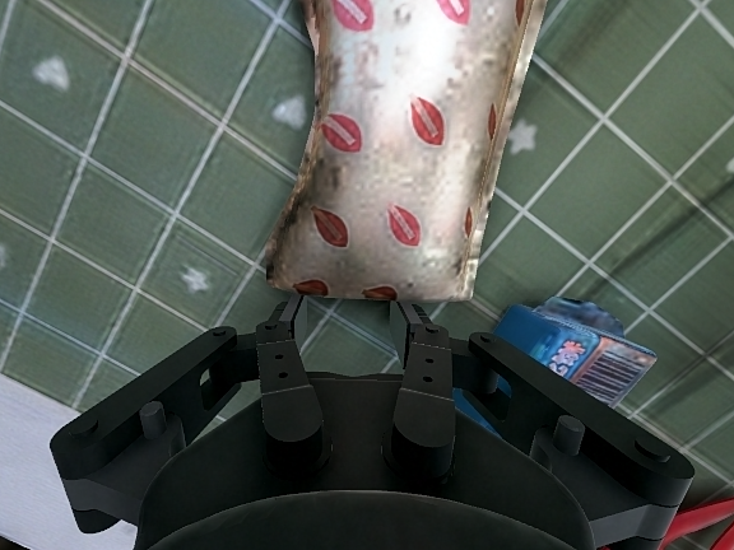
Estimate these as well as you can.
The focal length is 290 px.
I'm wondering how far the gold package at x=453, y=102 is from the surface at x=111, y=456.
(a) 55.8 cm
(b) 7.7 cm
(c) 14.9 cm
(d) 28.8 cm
c
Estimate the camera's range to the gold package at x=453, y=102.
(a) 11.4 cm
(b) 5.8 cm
a
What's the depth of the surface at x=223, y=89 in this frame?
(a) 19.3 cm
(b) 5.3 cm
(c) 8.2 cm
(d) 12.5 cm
d
